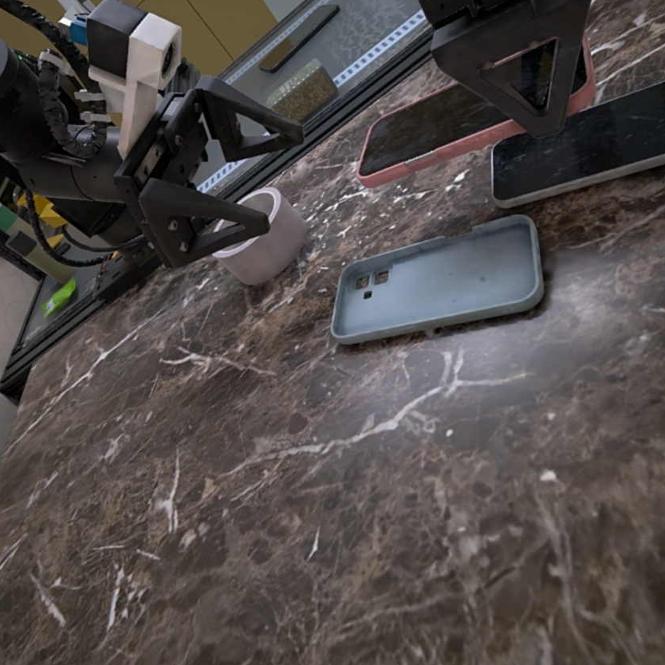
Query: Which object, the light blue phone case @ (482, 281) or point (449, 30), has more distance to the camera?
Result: light blue phone case @ (482, 281)
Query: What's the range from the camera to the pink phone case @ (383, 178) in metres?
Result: 0.328
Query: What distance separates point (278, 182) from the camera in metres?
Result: 0.587
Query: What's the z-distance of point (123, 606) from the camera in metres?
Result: 0.355
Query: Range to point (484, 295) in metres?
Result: 0.325
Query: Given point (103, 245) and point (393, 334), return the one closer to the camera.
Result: point (393, 334)
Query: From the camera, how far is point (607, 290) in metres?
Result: 0.282
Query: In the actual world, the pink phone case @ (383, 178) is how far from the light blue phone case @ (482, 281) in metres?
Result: 0.096
